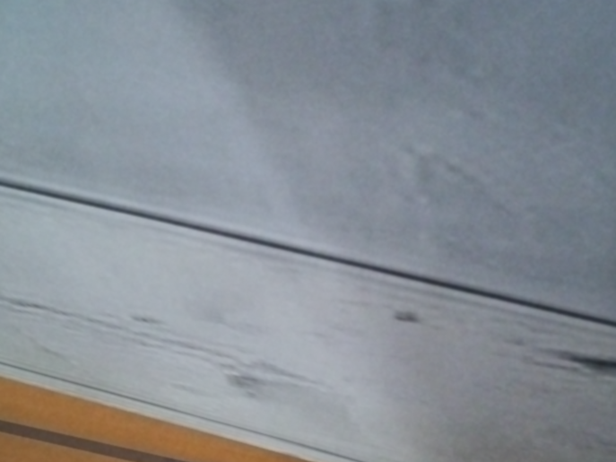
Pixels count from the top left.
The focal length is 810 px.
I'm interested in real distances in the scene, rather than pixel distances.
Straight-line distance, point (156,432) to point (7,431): 1.7 inches.
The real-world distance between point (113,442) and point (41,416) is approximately 0.9 inches.
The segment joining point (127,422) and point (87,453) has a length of 0.5 inches.
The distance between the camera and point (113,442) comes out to 8.9 inches.
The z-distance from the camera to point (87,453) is 8.8 inches.
